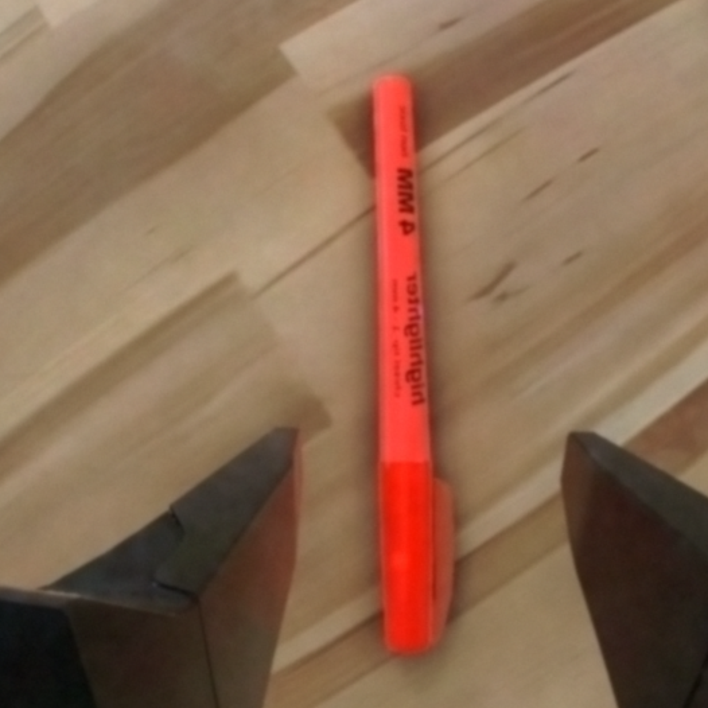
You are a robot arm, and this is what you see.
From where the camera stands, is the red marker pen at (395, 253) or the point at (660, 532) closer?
Going with the point at (660, 532).
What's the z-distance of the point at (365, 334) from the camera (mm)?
Maybe 167 millimeters.
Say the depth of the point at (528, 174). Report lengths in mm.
Estimated at 168 millimeters.
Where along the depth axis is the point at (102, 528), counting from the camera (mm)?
It's about 166 millimeters away.
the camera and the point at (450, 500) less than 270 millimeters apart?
yes
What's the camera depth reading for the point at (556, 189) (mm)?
I'd say 168 millimeters.
